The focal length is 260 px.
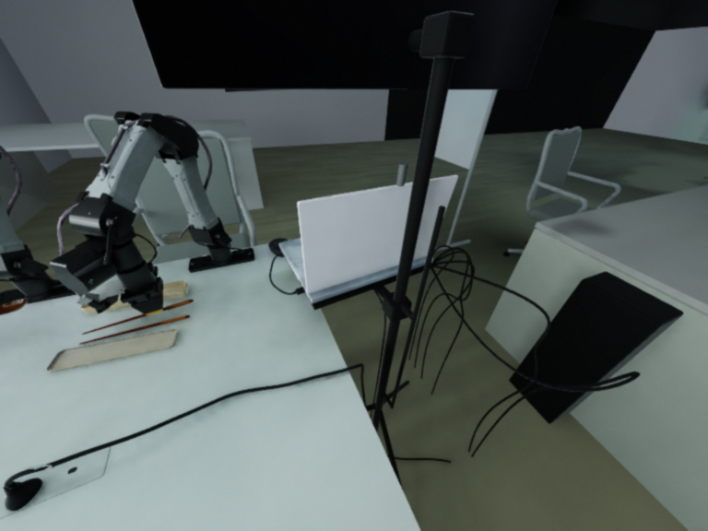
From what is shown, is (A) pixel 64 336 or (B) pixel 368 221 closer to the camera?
(B) pixel 368 221

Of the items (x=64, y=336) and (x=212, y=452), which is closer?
(x=212, y=452)

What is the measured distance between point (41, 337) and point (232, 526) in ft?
2.117

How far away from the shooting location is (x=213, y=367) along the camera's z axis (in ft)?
1.825

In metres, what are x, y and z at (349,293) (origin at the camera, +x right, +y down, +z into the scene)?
(-0.010, 0.066, 0.603)

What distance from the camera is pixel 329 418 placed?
1.580 feet

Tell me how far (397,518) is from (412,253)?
1.358 ft

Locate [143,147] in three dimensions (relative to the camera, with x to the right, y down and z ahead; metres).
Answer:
(-0.434, -0.242, 0.527)

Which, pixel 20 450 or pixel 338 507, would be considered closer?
pixel 338 507

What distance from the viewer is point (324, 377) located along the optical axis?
545 mm

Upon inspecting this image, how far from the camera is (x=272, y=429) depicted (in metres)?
0.464

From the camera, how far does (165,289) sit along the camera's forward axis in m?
0.738

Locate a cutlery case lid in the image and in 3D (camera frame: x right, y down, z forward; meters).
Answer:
[72, 356], at (-0.621, 0.200, 0.564)

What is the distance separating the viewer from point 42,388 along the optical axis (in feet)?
1.671

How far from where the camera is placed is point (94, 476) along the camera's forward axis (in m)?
0.403

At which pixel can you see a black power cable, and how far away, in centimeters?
(30, 469), 35.8 centimeters

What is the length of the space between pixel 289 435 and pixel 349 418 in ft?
0.368

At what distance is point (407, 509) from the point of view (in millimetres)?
383

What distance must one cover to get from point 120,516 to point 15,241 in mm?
700
